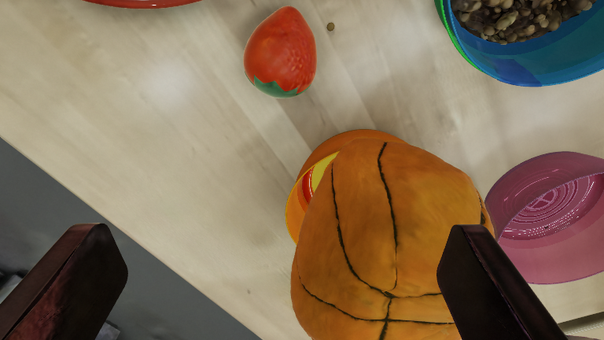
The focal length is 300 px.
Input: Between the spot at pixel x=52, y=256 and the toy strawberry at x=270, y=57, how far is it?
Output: 131 mm.
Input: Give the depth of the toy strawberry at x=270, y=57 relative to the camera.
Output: 163 mm.
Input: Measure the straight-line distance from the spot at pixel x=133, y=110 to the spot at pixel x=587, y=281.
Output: 487 mm.
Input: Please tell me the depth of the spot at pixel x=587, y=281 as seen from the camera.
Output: 338 mm.
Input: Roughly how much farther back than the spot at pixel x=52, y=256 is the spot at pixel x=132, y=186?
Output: 200 mm.
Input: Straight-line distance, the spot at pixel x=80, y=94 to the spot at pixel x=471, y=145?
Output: 297 mm.
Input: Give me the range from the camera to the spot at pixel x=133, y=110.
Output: 225 mm.
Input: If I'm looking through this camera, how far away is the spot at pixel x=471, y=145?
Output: 242 mm.
